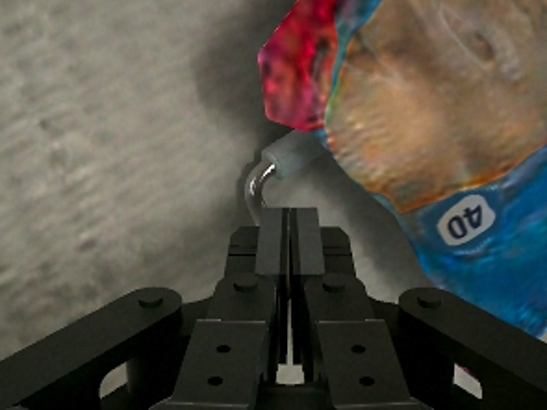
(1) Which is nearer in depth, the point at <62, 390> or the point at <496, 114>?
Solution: The point at <62, 390>
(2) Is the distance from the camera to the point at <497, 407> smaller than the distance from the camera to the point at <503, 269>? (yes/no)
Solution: Yes
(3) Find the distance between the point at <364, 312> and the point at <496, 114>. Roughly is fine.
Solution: Approximately 0.08 m
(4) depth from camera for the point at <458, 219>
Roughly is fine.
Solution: Approximately 0.24 m
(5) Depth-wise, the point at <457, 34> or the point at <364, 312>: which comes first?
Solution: The point at <364, 312>
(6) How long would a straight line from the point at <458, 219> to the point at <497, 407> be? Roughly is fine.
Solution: Approximately 0.09 m
